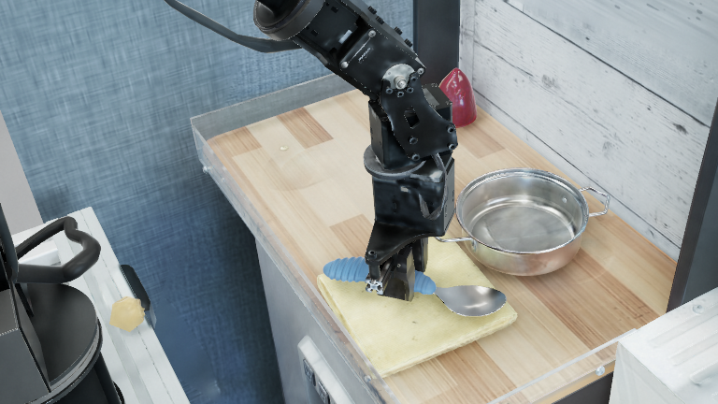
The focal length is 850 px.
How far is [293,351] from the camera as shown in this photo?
820mm

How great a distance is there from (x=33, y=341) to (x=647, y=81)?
0.42 m

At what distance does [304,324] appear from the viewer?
0.74 meters

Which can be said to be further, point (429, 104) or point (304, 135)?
point (304, 135)

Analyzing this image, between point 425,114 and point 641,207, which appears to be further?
point 641,207

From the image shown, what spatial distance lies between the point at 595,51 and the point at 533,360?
230mm

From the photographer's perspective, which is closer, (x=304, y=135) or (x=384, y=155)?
(x=384, y=155)

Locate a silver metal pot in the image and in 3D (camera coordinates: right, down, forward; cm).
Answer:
[507,209], at (11.7, 0.6, 67.2)

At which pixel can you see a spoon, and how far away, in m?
[464,304], 0.573 m

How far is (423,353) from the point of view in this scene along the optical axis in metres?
0.56

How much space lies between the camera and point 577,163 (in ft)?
2.25

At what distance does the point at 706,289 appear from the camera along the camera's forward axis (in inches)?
22.10

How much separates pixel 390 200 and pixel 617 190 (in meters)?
0.22

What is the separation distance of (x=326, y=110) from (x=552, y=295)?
30.5 cm

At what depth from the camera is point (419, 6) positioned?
73.6 centimetres

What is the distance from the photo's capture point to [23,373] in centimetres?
41.8

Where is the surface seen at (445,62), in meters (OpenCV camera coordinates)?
(0.081, -0.130, 0.790)

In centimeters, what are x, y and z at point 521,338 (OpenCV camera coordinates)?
(10.9, 9.1, 56.9)

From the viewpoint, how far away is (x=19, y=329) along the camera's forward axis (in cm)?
40.5
